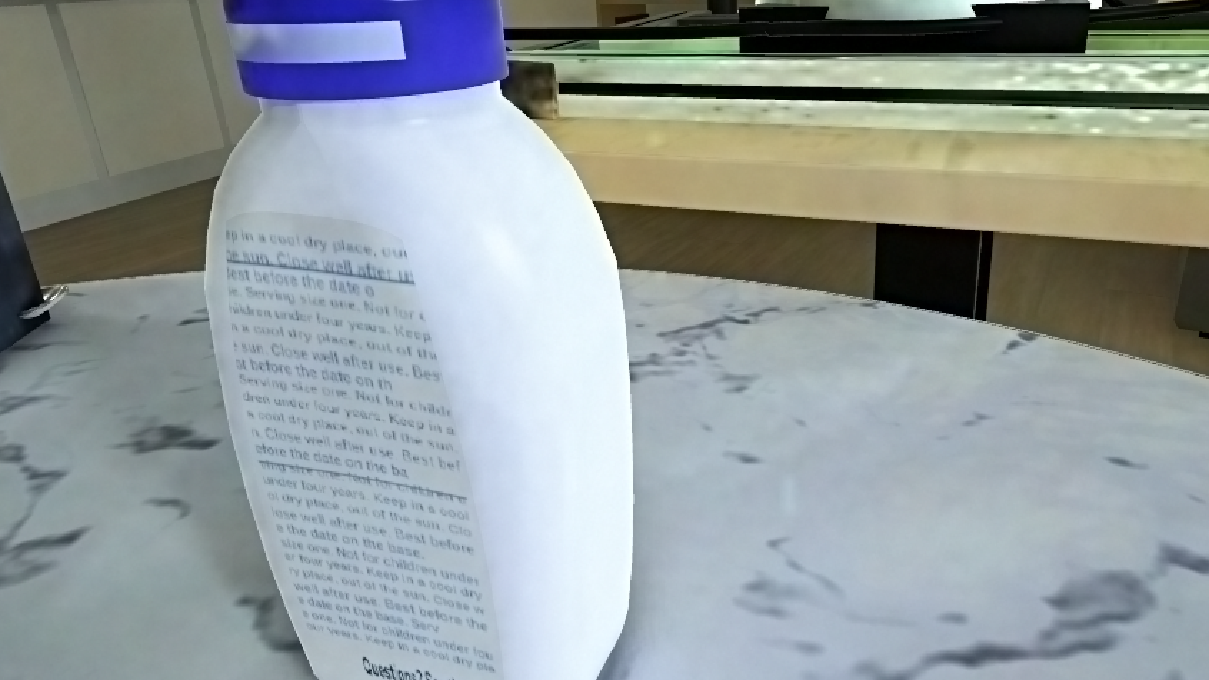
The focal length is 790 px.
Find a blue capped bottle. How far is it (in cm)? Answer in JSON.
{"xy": [410, 247], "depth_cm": 11.3}
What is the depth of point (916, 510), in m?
0.211
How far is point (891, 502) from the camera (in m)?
0.214
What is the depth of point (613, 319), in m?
0.138
